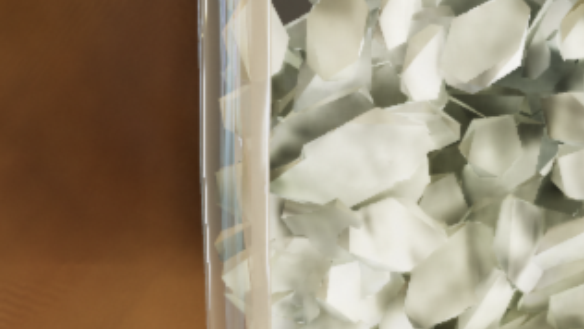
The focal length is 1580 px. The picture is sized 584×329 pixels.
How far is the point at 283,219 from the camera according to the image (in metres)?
0.222

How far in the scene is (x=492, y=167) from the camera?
21.6 cm

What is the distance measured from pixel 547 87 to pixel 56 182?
0.074m

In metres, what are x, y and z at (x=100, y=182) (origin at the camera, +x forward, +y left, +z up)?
(0.241, 0.029, -0.003)

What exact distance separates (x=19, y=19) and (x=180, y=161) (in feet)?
0.117

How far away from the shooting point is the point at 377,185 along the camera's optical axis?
0.218 metres

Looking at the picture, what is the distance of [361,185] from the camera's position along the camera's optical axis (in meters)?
0.217

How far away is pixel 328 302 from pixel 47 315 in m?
0.052

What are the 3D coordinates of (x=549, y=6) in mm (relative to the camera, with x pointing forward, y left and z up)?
(220, -36, 22)

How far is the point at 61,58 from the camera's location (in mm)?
228

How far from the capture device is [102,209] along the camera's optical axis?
24.3cm

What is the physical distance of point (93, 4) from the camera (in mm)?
225

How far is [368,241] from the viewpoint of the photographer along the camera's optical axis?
0.220 meters

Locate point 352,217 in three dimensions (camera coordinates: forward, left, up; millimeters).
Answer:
(217, -8, -7)

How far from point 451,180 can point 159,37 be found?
0.047m

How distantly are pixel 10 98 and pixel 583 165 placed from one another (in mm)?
82

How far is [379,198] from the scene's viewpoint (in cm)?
22.3
